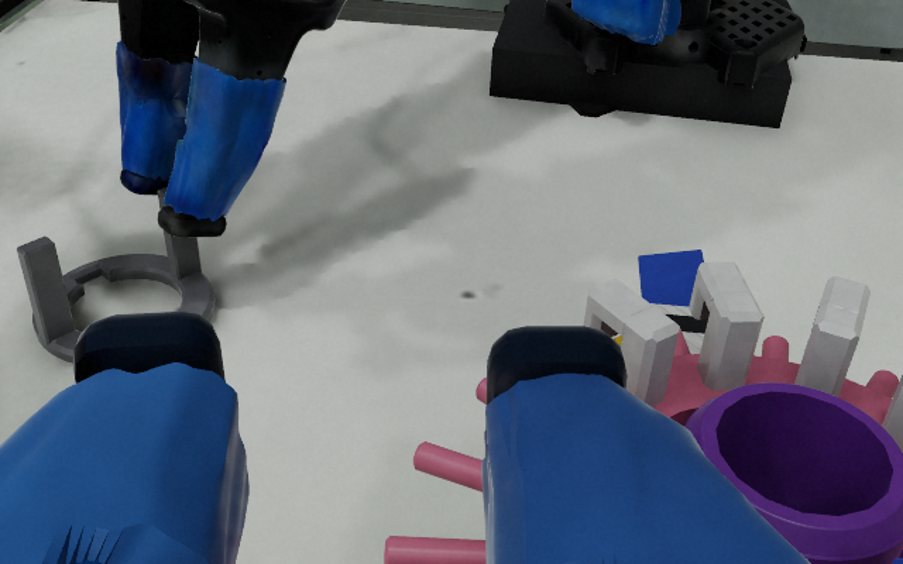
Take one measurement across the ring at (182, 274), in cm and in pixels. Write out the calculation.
Real size ≈ 5.2 cm
Opposite edges: (32, 307), (200, 255)
Size in pixels = √((200 − 32)² + (307 − 255)²) = 176 px
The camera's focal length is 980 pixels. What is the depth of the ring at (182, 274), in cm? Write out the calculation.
Distance from the camera = focal length × real size ÷ size in pixels = 980 × 5.2 ÷ 176 = 29.0 cm
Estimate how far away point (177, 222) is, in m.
0.262
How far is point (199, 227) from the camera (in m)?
0.267
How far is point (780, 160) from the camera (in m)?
0.385
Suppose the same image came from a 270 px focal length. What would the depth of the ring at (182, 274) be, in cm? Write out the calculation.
Distance from the camera = focal length × real size ÷ size in pixels = 270 × 5.2 ÷ 176 = 8.0 cm
